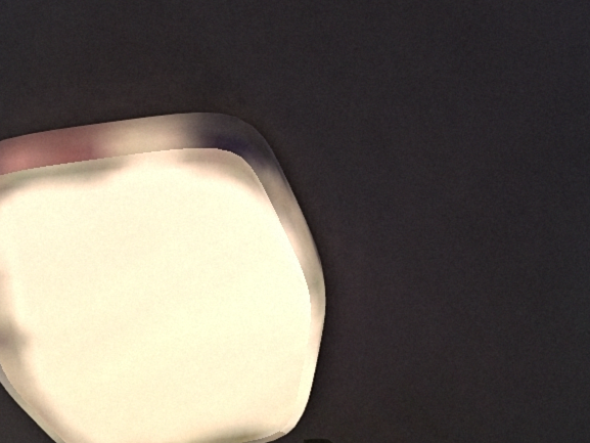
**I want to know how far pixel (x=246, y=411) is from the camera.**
14.1 centimeters

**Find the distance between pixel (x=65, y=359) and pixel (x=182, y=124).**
3.5 centimeters

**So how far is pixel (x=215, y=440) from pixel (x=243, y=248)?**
3.0 centimeters

